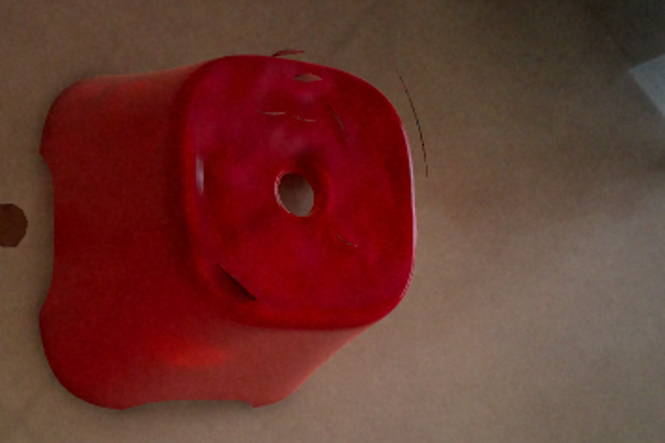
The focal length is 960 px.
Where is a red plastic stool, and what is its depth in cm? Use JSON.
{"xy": [200, 171], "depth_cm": 64.1}
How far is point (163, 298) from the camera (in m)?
0.66
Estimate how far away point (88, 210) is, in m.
0.73
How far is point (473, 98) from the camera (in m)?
1.05
